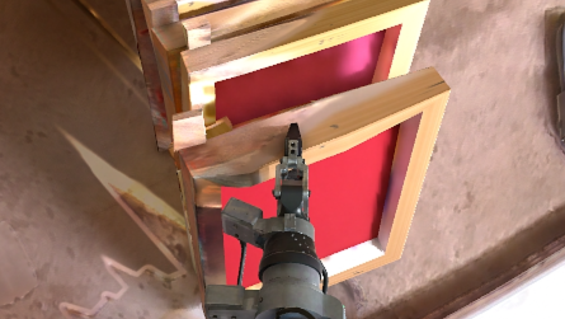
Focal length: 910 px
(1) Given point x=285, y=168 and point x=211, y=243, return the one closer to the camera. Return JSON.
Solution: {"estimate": "point x=285, y=168"}
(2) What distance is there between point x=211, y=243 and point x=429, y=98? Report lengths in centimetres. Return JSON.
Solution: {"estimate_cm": 33.9}
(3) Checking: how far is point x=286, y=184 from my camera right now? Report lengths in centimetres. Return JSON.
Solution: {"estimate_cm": 100.1}
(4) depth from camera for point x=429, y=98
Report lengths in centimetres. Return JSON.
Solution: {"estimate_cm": 110.7}
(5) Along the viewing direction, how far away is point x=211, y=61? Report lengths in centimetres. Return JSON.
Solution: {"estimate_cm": 107.3}
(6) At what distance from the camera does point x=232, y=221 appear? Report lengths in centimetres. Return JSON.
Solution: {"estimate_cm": 100.7}
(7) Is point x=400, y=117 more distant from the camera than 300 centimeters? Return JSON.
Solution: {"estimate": false}
